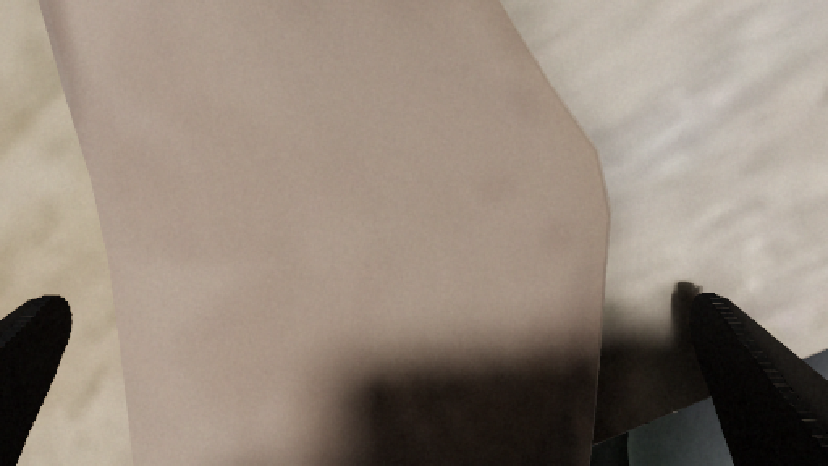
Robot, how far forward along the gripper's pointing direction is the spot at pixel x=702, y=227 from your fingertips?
0.8cm.
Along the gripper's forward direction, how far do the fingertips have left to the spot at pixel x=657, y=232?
0.9cm.
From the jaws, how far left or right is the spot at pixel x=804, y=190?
6.5cm right.
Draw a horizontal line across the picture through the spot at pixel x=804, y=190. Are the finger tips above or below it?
Below.
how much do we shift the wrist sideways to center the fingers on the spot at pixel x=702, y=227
5.1cm right.
